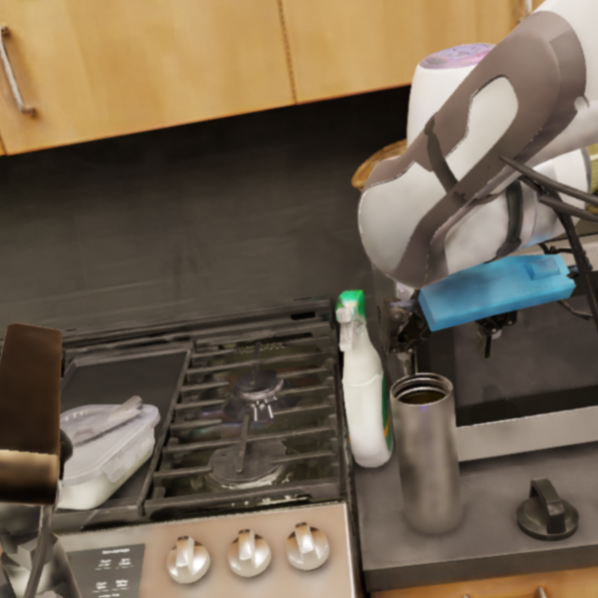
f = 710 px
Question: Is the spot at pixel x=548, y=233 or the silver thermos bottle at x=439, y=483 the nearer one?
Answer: the spot at pixel x=548, y=233

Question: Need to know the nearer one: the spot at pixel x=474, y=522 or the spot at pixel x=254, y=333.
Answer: the spot at pixel x=474, y=522

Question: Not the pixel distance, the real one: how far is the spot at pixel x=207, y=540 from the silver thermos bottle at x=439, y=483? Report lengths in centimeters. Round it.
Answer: 29 cm

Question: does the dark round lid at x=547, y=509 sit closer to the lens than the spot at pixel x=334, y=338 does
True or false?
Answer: true

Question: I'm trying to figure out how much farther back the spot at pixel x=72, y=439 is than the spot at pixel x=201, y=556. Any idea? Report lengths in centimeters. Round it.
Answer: 13 cm

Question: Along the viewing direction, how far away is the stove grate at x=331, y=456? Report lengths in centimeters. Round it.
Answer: 92 cm

